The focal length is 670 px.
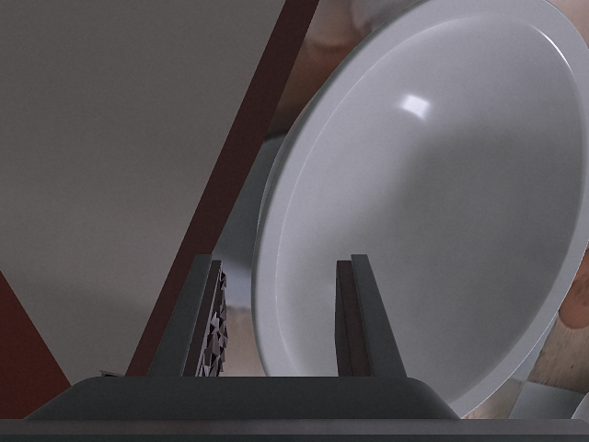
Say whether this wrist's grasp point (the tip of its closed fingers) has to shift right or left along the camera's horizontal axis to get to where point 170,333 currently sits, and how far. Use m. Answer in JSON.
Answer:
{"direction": "left", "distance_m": 0.018}

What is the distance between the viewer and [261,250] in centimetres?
15.1

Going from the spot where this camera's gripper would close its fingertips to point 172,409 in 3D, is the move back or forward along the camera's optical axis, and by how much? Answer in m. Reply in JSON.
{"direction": "back", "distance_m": 0.110}

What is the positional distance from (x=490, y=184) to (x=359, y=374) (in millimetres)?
151

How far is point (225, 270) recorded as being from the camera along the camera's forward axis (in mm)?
204

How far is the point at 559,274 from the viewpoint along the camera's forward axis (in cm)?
23.1

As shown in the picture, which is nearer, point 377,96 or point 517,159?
point 377,96

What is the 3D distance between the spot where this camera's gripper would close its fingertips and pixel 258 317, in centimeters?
1.6

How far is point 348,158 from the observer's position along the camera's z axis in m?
0.21

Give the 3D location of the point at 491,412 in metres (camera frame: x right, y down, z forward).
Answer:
(0.094, 0.091, 0.319)

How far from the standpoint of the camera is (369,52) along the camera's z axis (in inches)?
5.97

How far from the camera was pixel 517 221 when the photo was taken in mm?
237

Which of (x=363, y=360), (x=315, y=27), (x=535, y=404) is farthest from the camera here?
(x=535, y=404)

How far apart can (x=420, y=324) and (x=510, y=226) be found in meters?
0.05

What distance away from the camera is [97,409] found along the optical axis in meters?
0.03

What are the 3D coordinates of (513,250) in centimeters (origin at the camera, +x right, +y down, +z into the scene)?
(7.8, 1.1, 23.8)

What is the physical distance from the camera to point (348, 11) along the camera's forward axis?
0.20 meters

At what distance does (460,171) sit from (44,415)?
0.715 ft

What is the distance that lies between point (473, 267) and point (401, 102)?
68 mm

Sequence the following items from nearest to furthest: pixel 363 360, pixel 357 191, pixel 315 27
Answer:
pixel 363 360 → pixel 315 27 → pixel 357 191

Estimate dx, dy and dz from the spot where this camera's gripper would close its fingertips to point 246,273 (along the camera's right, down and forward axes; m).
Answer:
(-0.012, 0.000, 0.066)

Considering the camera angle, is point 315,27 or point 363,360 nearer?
point 363,360

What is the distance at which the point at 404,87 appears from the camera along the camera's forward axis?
21.0 cm

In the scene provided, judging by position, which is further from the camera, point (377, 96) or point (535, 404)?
point (535, 404)

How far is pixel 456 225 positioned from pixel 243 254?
3.24 inches

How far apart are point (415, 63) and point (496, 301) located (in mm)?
91

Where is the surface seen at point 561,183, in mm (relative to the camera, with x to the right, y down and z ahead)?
(90, -13, 226)
